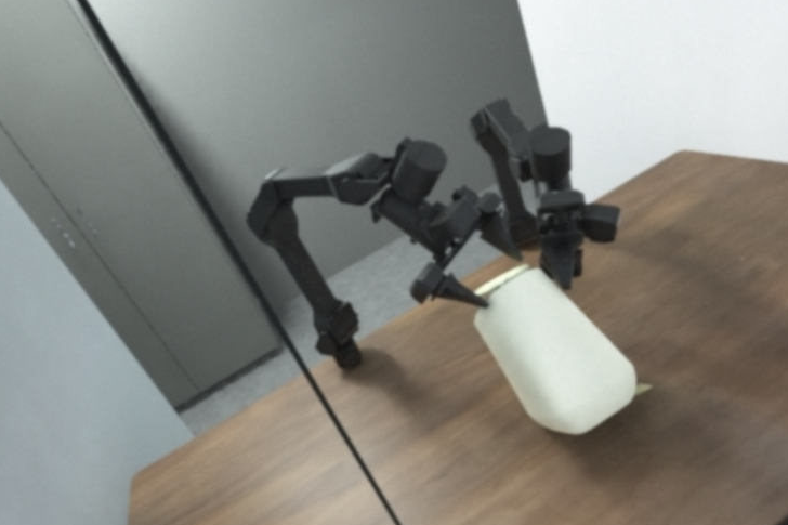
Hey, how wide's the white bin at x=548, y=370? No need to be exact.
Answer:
14 cm
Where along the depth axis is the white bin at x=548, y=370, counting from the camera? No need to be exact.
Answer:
68 cm
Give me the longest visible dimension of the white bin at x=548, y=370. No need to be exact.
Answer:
23 cm
